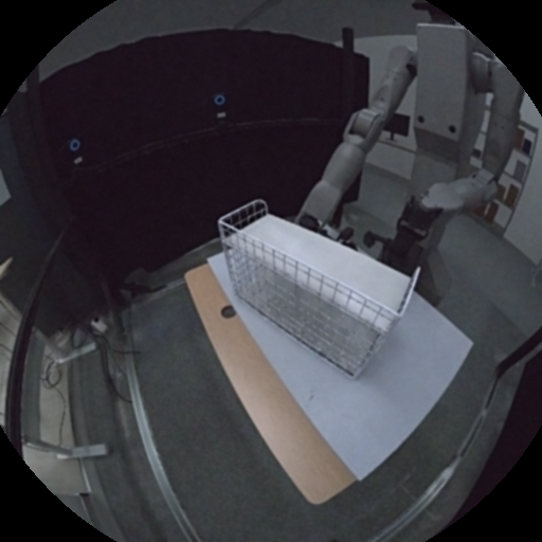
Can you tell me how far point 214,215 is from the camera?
142.6 centimetres

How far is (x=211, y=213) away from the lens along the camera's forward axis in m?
1.409

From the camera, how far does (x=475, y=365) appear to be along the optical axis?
33.85 inches

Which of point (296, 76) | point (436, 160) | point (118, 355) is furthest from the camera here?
point (118, 355)

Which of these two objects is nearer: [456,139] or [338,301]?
[338,301]

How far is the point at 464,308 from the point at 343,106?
6.092 feet

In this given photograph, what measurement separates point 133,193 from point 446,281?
6.151 ft

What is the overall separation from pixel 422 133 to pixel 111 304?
6.057 ft

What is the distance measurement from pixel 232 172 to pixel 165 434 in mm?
1578

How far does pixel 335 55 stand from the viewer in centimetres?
94.1

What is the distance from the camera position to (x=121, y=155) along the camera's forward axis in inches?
33.42

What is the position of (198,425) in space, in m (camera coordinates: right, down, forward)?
(-0.362, 0.768, 0.837)

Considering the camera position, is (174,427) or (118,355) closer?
(174,427)

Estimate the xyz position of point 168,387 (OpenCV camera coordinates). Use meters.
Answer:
(-0.567, 0.650, 0.978)

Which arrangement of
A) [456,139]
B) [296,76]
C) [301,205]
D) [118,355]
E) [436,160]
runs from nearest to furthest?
[456,139] < [436,160] < [296,76] < [118,355] < [301,205]

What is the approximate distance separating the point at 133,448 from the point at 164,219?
1.387 meters

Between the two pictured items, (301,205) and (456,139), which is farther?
(301,205)

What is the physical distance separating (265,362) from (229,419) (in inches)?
25.97

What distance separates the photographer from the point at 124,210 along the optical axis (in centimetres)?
102.3

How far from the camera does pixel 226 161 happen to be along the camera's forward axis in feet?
3.924

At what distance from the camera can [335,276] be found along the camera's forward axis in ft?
1.238

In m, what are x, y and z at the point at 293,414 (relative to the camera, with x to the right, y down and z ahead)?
(0.049, 0.311, 0.393)

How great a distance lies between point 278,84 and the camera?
100.8cm
